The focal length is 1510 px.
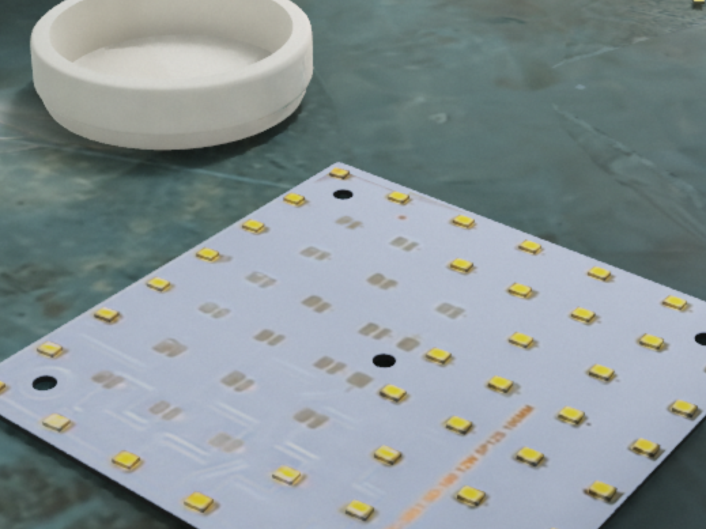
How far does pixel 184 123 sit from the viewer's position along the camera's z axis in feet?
1.032

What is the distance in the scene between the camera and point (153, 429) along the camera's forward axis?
0.239 meters

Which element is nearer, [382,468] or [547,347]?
[382,468]

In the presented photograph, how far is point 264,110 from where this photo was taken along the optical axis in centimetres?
32.2

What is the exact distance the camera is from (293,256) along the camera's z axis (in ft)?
0.927

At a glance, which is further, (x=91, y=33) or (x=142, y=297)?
(x=91, y=33)

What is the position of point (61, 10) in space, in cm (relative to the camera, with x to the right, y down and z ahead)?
(-6.7, -5.8, 34.4)

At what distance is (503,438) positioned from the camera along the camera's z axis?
23.7 centimetres

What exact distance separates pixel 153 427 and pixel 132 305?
3.6 cm

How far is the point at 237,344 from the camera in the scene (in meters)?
0.258

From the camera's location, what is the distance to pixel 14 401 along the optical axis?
24.4 centimetres

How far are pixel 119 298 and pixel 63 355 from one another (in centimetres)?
1.9

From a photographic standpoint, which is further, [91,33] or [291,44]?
[91,33]

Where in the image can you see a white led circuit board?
[585, 350]

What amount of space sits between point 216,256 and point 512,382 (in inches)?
2.56

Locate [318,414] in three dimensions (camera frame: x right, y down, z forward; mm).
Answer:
(-5, 24, 242)

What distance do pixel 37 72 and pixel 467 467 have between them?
0.148m

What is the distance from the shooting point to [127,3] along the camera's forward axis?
0.359 metres
